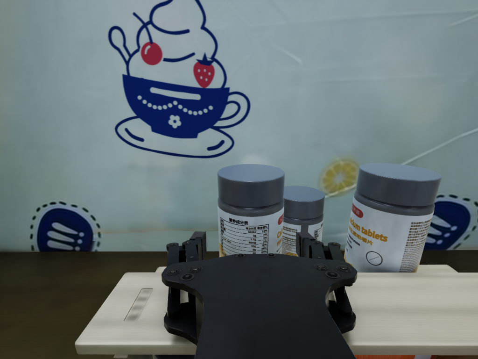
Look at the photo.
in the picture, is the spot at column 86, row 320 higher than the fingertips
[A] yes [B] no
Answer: B
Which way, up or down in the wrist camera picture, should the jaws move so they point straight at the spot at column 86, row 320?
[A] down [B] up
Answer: A
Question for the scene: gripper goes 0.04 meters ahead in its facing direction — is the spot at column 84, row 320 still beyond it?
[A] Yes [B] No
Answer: A
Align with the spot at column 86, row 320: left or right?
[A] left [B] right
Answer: A
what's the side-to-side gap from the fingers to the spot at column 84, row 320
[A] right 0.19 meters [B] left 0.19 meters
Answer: B
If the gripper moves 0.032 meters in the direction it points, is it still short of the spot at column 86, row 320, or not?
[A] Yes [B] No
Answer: A
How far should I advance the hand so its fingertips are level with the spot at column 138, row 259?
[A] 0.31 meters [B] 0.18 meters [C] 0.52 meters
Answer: B
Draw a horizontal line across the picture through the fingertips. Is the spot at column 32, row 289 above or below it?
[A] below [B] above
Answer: A
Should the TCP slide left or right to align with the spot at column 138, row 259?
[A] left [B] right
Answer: A
